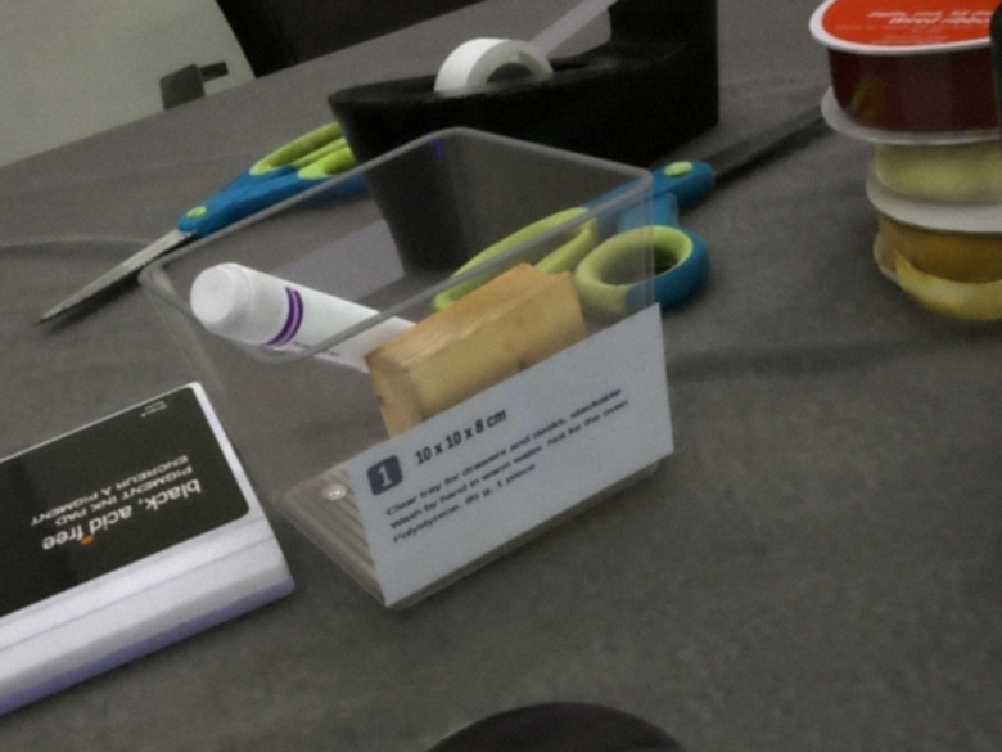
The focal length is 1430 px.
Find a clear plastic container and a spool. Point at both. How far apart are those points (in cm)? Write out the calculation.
Clear plastic container: at (542, 315), depth ≈ 31.6 cm
Spool: at (915, 251), depth ≈ 39.2 cm
Offset in the image plane ≈ 11.8 cm
Depth offset = 39.2 - 31.6 = 7.6 cm
Distance = √(offset in the image plane² + depth offset²) = √(11.8² + 7.6²) = 14.0 cm
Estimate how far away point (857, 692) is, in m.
0.275
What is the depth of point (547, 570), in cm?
34.1
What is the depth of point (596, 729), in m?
0.147
